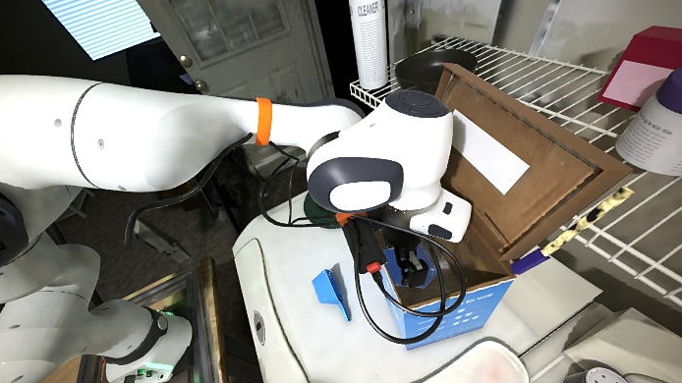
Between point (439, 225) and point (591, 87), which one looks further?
point (591, 87)

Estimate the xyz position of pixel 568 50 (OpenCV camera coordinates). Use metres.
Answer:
(0.492, -0.307, 0.580)

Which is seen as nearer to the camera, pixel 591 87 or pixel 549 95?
pixel 591 87

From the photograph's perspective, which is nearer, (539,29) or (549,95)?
(539,29)

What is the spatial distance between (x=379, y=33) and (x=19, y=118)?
60.3 centimetres

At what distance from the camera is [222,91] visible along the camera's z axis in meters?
1.758

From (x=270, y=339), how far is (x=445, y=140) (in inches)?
24.64

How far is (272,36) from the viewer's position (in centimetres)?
171.0

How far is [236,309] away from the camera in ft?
5.503

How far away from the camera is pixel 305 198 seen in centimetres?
86.8

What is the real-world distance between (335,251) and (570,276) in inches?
19.60

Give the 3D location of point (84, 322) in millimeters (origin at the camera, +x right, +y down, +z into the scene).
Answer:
(-483, 246, 437)

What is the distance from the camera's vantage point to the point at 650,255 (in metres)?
0.634

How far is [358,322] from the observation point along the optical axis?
0.579m

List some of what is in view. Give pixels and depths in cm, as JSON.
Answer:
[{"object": "light blue scoop", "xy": [322, 288], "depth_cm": 58.7}, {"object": "white tub", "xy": [661, 146], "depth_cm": 34.0}, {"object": "white bottle", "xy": [369, 61], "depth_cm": 61.8}, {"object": "white appliance", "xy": [289, 379], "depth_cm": 54.9}]

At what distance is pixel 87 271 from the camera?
0.468 m

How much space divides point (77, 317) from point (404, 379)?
2.059 feet

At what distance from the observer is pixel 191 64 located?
5.143 feet
